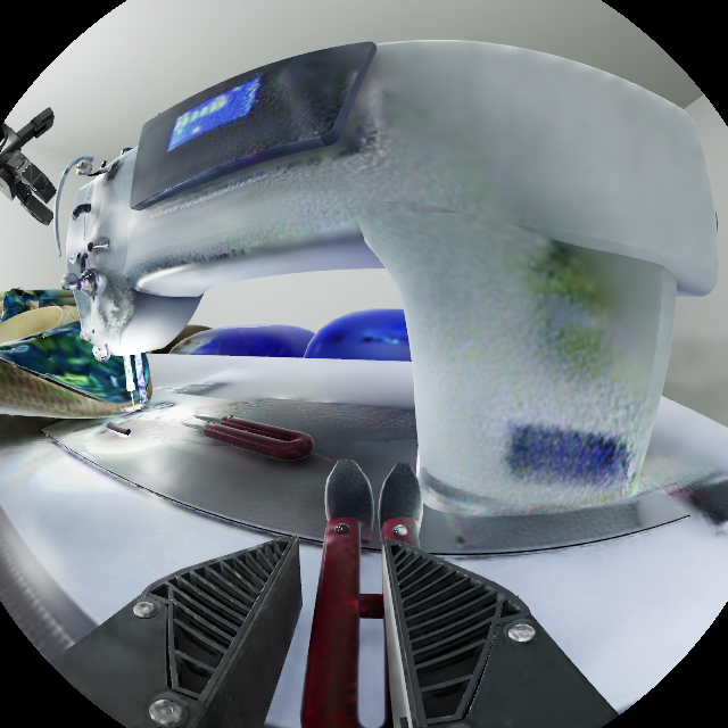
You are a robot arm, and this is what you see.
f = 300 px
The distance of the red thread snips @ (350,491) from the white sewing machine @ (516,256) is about 11.8 cm.
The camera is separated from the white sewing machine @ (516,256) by 10.1 cm.
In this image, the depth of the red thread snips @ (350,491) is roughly 12.0 cm.
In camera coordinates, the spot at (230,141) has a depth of 10.7 cm.
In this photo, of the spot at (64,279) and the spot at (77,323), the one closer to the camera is the spot at (64,279).
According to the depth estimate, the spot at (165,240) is 13.9 cm from the camera.
